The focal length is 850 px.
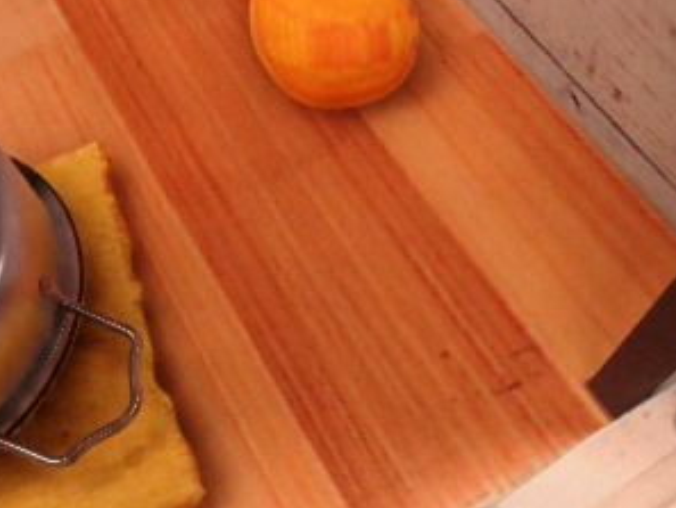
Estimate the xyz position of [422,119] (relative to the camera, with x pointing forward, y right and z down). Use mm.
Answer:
(244, 24, -39)

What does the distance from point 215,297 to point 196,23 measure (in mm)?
94

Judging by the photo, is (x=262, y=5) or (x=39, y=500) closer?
(x=39, y=500)

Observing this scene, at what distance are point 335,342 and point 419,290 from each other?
0.085 ft

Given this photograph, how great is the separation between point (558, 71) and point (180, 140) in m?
0.108

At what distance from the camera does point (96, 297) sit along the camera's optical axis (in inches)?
8.36

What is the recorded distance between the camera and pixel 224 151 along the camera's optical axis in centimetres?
24.0

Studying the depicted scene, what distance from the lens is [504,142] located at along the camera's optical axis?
241mm

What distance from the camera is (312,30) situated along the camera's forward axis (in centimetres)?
22.8

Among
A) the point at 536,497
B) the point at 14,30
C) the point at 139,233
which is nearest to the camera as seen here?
the point at 536,497

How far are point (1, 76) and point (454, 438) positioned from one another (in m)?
0.171

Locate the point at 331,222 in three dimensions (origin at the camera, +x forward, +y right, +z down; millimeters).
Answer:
(230, -2, -9)

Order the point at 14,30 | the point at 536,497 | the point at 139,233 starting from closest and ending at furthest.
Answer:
1. the point at 536,497
2. the point at 139,233
3. the point at 14,30

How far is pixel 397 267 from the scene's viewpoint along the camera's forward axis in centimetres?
22.4

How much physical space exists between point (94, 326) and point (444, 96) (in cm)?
11.9

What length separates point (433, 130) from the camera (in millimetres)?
243

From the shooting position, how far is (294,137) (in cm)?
24.2

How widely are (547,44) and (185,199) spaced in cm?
10.9

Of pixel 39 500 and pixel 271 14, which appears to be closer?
pixel 39 500

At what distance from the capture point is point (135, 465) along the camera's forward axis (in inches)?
7.52

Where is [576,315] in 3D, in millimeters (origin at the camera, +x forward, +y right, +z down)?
(219, 60, 15)

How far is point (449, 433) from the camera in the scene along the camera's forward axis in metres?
0.206
